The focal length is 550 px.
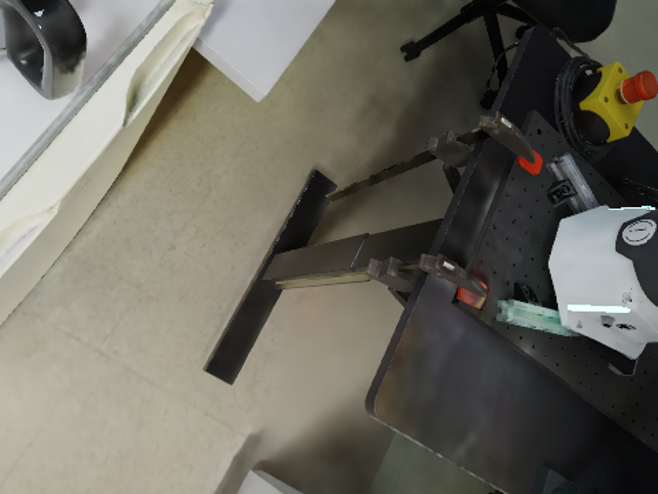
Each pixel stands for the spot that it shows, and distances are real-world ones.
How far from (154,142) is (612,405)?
115.5cm

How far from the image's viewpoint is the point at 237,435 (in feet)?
4.63

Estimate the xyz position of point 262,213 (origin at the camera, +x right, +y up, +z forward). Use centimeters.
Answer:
(-18.3, 9.2, 150.8)

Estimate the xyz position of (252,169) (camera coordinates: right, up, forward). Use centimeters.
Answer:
(-20.9, 21.3, 150.9)

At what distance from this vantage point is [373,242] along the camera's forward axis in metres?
0.99

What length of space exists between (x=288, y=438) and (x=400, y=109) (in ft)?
3.49

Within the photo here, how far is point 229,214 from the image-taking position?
4.801ft

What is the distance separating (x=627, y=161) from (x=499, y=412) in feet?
1.54

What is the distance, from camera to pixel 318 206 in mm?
1485

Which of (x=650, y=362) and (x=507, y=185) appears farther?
(x=650, y=362)

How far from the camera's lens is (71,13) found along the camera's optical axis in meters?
0.39

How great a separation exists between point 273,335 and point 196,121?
60.5 centimetres

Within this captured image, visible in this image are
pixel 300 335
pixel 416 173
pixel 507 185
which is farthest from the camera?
pixel 416 173

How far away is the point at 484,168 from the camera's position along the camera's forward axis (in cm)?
71.1

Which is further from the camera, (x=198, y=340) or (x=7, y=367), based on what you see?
(x=198, y=340)

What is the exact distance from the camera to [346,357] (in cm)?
158.2

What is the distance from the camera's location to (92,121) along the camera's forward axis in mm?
537
